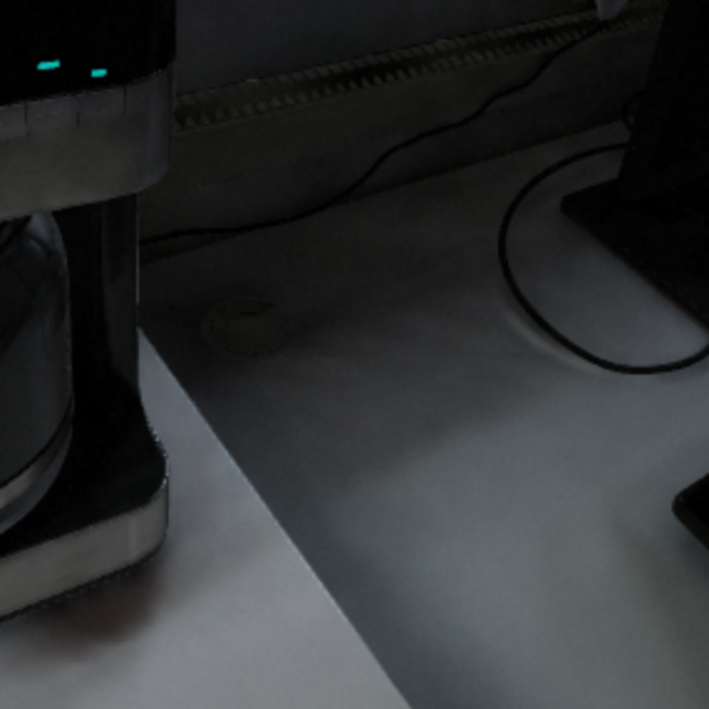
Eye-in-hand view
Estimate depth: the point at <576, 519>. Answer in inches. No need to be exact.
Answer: 30 inches
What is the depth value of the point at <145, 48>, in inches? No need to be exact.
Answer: 13 inches
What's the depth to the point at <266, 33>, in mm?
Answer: 838 millimeters
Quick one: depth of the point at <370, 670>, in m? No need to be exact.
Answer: 0.51 meters
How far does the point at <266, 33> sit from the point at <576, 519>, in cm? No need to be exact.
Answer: 45 centimeters
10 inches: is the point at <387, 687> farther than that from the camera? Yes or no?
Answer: yes
